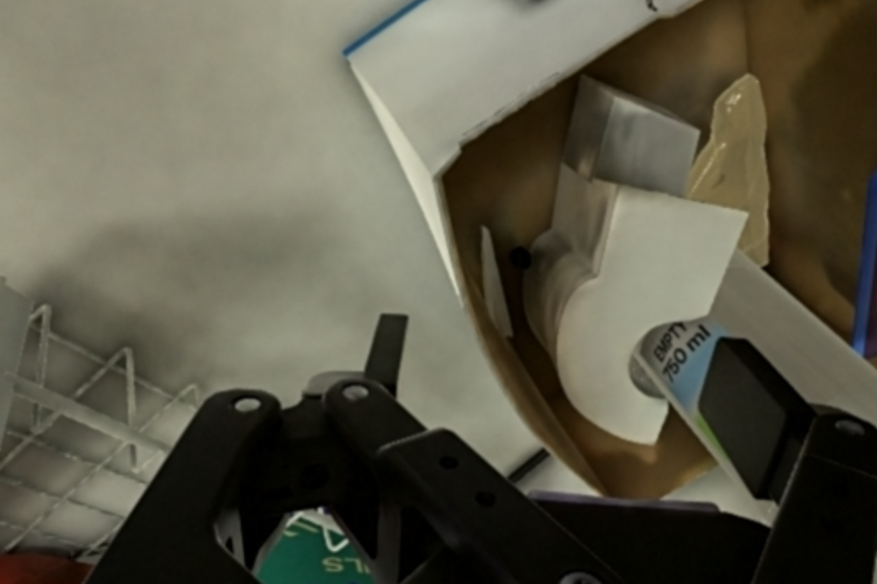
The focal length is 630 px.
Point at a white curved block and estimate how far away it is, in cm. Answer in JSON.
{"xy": [635, 220], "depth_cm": 28.5}
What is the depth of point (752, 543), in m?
0.091
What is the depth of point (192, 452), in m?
0.097
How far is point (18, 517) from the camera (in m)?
0.403
